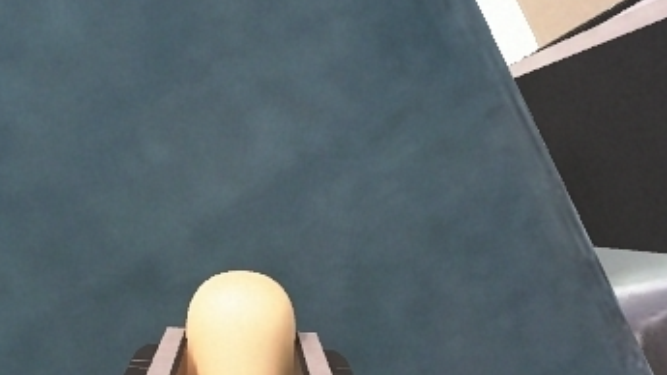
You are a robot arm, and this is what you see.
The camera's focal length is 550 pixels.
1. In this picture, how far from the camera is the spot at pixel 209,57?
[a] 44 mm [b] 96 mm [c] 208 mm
c
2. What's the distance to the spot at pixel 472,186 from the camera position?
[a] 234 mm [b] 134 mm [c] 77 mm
a
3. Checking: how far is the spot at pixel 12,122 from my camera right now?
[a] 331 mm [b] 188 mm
b
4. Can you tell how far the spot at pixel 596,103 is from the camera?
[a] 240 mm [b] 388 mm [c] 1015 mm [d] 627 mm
b
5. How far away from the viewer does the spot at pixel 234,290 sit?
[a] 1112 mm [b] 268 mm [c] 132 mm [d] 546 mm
c
